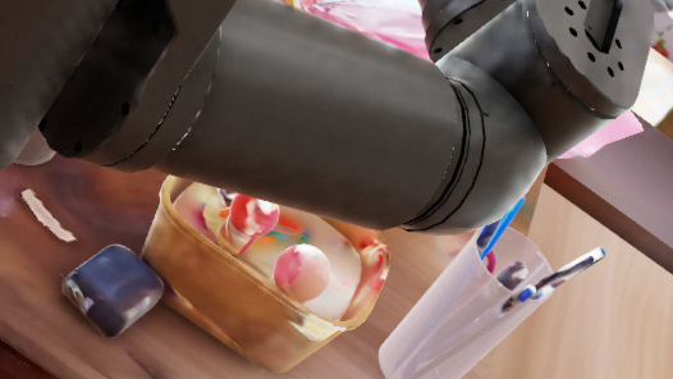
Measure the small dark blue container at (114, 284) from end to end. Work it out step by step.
True size ≈ 5.3 cm
Edges: (87, 261), (141, 316)
Apparent size = √((141 − 87)² + (316 − 261)²) = 77 px
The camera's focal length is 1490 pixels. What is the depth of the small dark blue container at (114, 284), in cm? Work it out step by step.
Distance = focal length × true size / apparent size = 1490 × 5.3 / 77 = 102.6 cm
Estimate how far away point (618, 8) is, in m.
0.774
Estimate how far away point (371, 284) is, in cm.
109.6
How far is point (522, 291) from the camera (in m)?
1.059
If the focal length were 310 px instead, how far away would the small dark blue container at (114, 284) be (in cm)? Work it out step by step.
Distance = focal length × true size / apparent size = 310 × 5.3 / 77 = 21.3 cm
